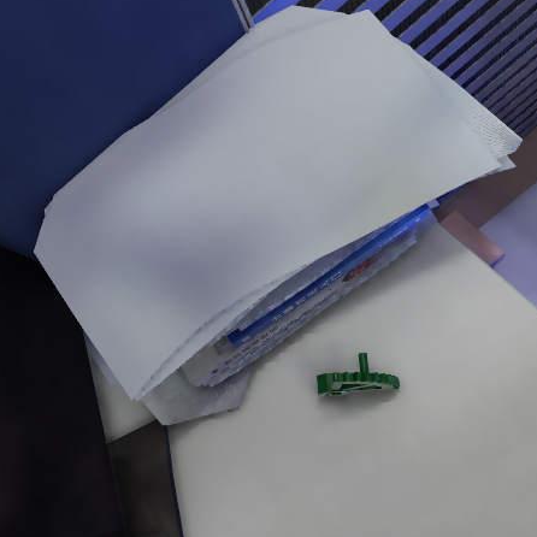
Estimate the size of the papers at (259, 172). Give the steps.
Physical size ~ 40.2 cm
Opposite edges: (61, 295), (433, 66)
Apparent size = sqrt((433 - 61)**2 + (295 - 66)**2) = 437 px
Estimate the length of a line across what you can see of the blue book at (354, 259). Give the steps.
Physical size ~ 22.3 cm
Opposite edges: (231, 342), (429, 210)
Apparent size = sqrt((429 - 231)**2 + (342 - 210)**2) = 238 px
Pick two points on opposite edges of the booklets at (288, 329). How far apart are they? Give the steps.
Physical size ~ 26.2 cm
Opposite edges: (209, 386), (416, 238)
Apparent size = sqrt((416 - 209)**2 + (386 - 238)**2) = 254 px
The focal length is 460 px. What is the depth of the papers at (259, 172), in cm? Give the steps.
Distance from the camera = focal length * physical size / apparent size = 460 * 40.2 / 437 = 42.3 cm
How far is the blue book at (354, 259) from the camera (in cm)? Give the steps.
Distance from the camera = focal length * physical size / apparent size = 460 * 22.3 / 238 = 43.1 cm
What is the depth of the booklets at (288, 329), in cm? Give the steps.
Distance from the camera = focal length * physical size / apparent size = 460 * 26.2 / 254 = 47.4 cm
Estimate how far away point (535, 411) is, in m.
0.396
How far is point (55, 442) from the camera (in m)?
0.432
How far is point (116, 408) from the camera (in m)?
0.549
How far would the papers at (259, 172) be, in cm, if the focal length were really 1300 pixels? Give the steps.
Distance from the camera = focal length * physical size / apparent size = 1300 * 40.2 / 437 = 119.6 cm
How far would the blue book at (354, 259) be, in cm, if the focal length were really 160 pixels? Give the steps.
Distance from the camera = focal length * physical size / apparent size = 160 * 22.3 / 238 = 15.0 cm
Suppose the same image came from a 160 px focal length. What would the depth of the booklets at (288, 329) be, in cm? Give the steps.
Distance from the camera = focal length * physical size / apparent size = 160 * 26.2 / 254 = 16.5 cm
